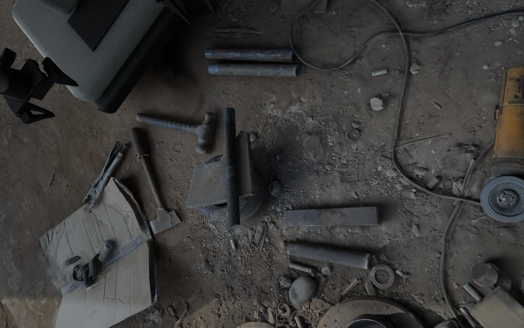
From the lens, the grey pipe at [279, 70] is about 37.9 inches away.
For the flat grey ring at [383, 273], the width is 2.1 inches.
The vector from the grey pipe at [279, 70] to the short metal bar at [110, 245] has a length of 28.1 inches.
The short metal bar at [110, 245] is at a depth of 44.7 inches.
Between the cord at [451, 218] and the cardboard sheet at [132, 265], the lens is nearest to the cord.
